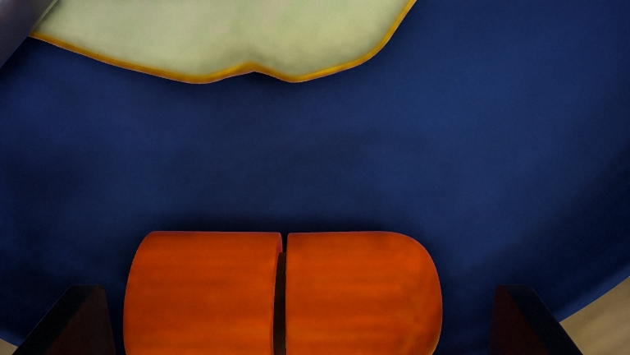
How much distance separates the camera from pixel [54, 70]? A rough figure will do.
5 inches.
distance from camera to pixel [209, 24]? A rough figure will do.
4 inches.
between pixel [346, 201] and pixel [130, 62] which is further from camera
Pixel [346, 201].
